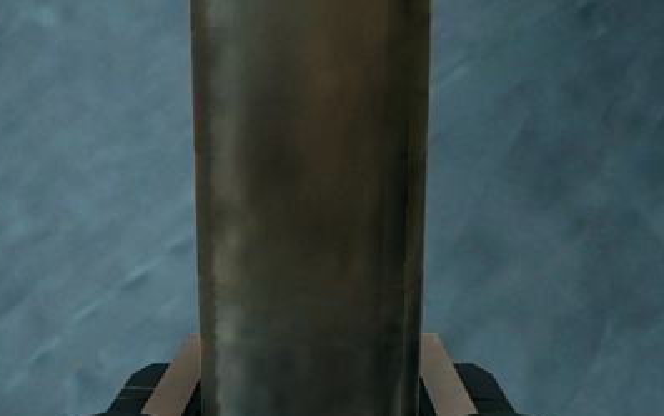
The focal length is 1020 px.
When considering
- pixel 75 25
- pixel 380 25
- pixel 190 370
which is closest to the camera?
pixel 380 25

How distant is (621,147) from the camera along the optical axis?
25.7 centimetres

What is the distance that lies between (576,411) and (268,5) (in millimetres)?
195

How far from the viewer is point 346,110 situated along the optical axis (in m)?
0.105

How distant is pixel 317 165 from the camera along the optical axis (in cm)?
10.7

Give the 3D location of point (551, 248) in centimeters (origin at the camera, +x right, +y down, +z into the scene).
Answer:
(5.6, 1.0, 26.1)

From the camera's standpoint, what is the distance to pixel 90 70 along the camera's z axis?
25.1cm

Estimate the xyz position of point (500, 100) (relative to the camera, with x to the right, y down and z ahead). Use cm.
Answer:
(4.2, -2.7, 25.4)

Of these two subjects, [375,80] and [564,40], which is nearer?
[375,80]

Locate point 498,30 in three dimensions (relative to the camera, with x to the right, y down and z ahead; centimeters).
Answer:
(4.1, -4.4, 25.1)

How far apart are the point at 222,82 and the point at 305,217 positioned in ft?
0.055

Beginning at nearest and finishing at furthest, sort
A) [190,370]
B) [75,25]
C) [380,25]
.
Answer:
1. [380,25]
2. [190,370]
3. [75,25]

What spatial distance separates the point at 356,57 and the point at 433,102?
152mm

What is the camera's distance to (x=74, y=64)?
0.823 ft

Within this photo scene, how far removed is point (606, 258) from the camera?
26.2 centimetres

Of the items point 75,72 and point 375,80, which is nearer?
point 375,80

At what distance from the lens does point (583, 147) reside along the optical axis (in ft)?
0.842

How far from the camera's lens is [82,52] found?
0.822 ft

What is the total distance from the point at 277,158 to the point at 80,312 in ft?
0.554

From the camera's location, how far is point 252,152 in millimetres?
106

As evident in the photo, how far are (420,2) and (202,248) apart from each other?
36 mm

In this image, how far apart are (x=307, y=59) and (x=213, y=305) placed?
0.097 feet

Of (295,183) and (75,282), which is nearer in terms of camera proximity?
(295,183)
